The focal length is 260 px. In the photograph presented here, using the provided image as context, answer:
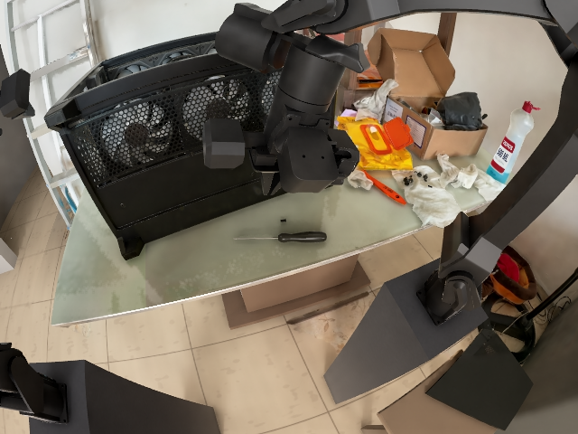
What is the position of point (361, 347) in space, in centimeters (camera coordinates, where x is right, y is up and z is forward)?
(16.0, -28.7, 51.9)

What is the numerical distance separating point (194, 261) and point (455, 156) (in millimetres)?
715

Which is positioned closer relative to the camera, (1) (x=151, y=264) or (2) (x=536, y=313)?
(1) (x=151, y=264)

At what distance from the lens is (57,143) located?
2.909 ft

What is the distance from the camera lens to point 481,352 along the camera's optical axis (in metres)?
0.58

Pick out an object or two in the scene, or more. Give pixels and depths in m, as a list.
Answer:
- large white cloth [418, 193]: 0.517 m
- yellow wet wipes pack [394, 138]: 0.608 m
- black panel [483, 381]: 0.521 m
- metal ladder [90, 34]: 0.637 m

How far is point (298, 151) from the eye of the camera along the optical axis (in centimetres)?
23.6

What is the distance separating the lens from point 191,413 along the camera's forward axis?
2.004 feet

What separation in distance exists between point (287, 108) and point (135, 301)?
1.152ft

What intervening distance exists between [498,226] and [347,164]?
0.564 feet

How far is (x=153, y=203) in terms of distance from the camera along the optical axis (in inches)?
15.37

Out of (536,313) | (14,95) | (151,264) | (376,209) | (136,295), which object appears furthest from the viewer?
(536,313)

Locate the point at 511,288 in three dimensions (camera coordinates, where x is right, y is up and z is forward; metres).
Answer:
(1.187, -0.383, 1.024)

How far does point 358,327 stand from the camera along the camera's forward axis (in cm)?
51.4

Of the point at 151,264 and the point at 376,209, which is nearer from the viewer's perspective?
the point at 151,264

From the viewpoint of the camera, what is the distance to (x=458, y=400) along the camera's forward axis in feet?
1.63

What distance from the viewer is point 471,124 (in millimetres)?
578

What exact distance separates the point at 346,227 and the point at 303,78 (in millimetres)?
298
